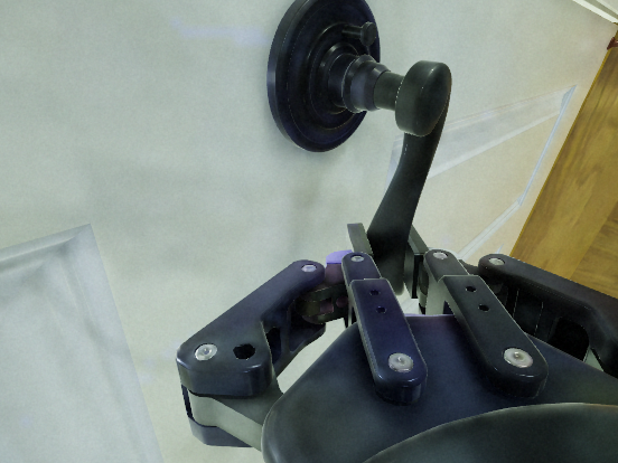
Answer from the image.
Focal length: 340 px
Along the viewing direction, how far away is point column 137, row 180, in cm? 11.2 cm
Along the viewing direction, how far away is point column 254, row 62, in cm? 12.3 cm
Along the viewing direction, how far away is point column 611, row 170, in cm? 77.3 cm
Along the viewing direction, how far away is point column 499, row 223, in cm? 65.6 cm
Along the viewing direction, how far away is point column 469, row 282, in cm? 10.0 cm
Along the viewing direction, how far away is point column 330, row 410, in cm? 7.1 cm
